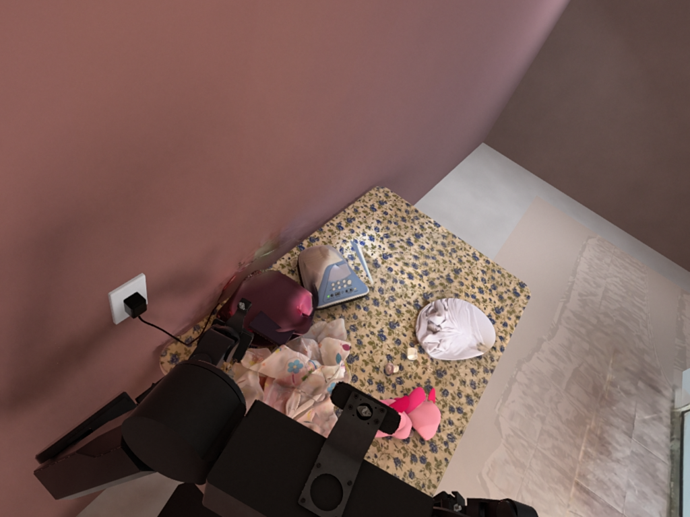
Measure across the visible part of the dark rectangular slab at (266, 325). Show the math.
True span ≈ 11.2 cm
Opposite edges: (254, 318), (289, 339)
Apparent span = sqrt((289 - 254)^2 + (339 - 318)^2) = 41 px
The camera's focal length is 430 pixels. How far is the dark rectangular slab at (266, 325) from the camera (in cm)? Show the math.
Depth = focal length * true span / apparent span = 430 * 11.2 / 41 = 117.5 cm
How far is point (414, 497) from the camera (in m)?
0.54
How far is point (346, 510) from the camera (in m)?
0.50
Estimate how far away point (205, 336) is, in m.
0.92
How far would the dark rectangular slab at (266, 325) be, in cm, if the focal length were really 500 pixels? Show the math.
Depth = focal length * true span / apparent span = 500 * 11.2 / 41 = 136.6 cm
